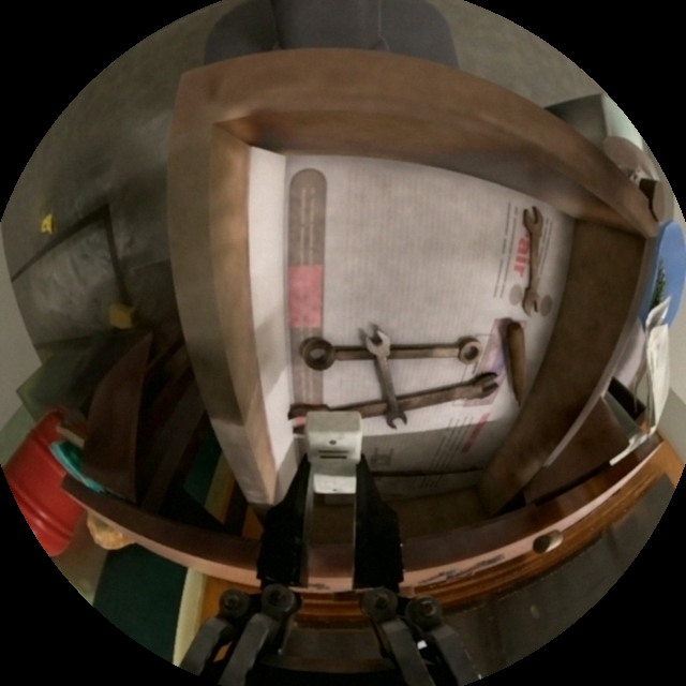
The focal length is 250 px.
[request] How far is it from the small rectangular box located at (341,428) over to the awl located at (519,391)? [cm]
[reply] around 18.3 cm
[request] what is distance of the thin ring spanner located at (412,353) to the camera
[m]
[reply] around 0.169 m
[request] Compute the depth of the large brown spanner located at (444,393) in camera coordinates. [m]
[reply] around 0.188 m
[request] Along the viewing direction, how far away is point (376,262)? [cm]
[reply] around 14.6 cm
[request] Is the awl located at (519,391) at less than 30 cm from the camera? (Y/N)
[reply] Y
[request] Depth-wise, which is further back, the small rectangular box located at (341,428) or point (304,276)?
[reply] point (304,276)
